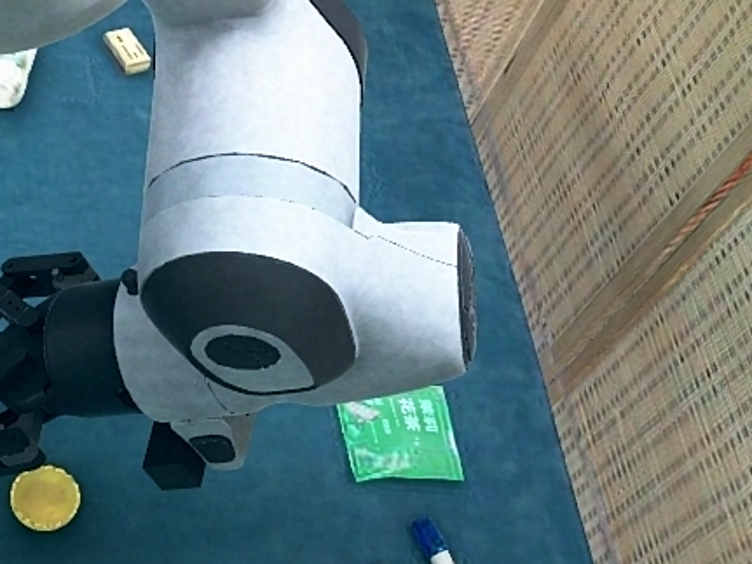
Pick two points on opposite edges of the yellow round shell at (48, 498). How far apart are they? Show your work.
Real size ≈ 4.7 cm
Opposite edges: (10, 498), (79, 498)
Size in pixels = 79 − 10 = 69 px
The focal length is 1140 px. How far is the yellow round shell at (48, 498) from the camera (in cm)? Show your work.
Distance = focal length × real size ÷ size in pixels = 1140 × 4.7 ÷ 69 = 77.7 cm
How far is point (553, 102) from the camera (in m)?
1.604
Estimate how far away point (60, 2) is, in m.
0.289
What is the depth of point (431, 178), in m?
1.100
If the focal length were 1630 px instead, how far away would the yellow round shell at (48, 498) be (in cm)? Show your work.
Distance = focal length × real size ÷ size in pixels = 1630 × 4.7 ÷ 69 = 111.0 cm
